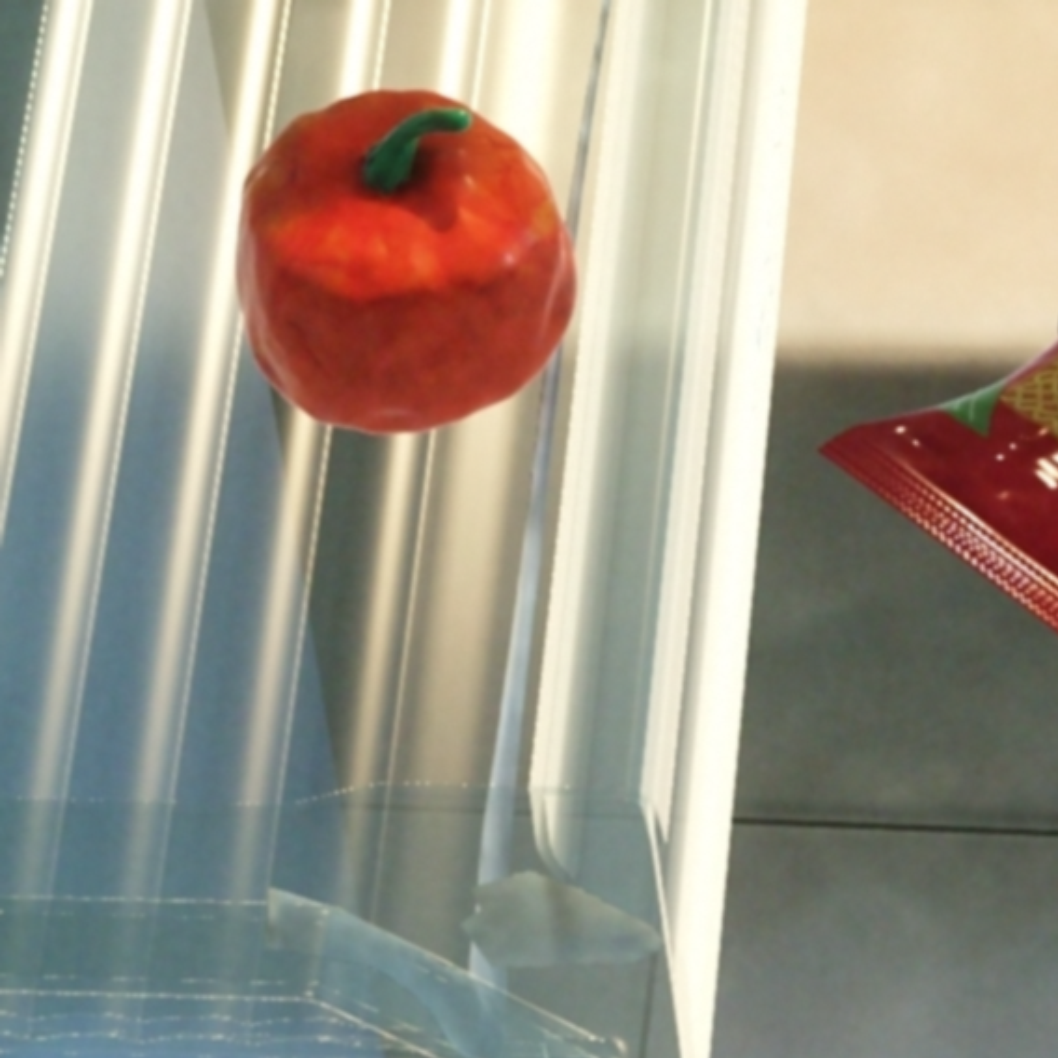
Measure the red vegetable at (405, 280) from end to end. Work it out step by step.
Actual span: about 7.8 cm
Endpoints: (344, 96), (453, 422)
Span in pixels = sqrt((453 - 344)^2 + (422 - 96)^2) = 344 px
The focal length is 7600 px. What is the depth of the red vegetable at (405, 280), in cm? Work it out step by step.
Distance = focal length * actual span / span in pixels = 7600 * 7.8 / 344 = 172.3 cm
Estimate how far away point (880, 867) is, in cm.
267.7
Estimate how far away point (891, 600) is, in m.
2.747
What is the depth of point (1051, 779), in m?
2.696
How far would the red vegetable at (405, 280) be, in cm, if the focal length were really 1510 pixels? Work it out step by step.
Distance = focal length * actual span / span in pixels = 1510 * 7.8 / 344 = 34.2 cm
